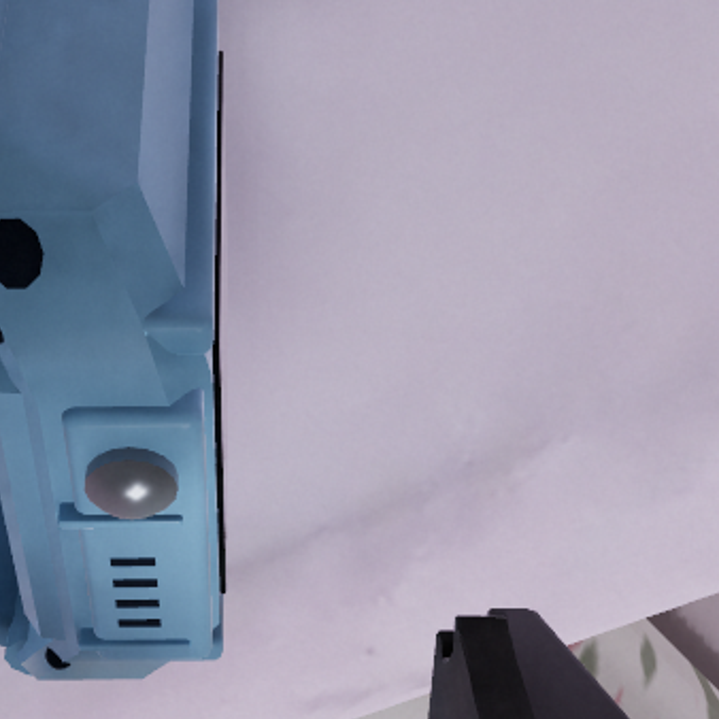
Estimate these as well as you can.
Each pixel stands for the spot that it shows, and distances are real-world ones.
1. The point at (173, 245) from the point at (32, 269), distance?
0.009 meters.
2. Camera distance of the point at (173, 245)?
0.090 meters.
3. distance from camera to the point at (45, 445)?
0.092 meters.
